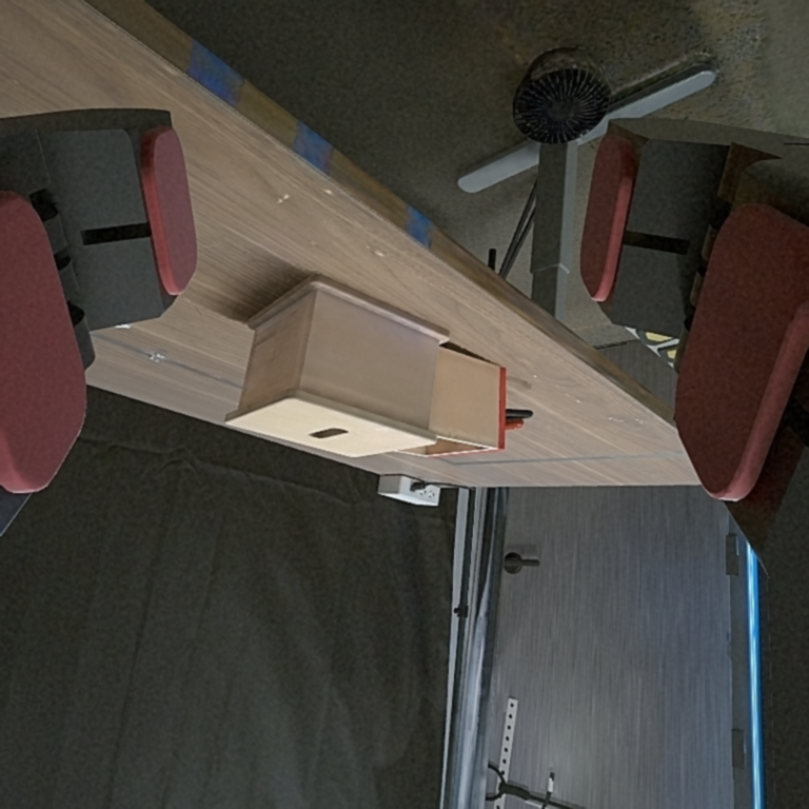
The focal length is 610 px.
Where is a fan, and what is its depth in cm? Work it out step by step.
Pixel: (575, 89)
Edges: (514, 95), (610, 95)
Size in the image = 610 − 514 = 96 px
True size ≈ 20.3 cm
Distance = focal length × true size ÷ size in the image = 610 × 20.3 ÷ 96 = 129.0 cm
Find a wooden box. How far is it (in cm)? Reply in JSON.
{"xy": [315, 342], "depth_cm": 50.3}
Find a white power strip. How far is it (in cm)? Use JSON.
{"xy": [414, 486], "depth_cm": 137.9}
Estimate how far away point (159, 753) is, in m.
1.005
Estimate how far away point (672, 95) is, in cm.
130.8
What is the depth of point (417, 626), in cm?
143.1
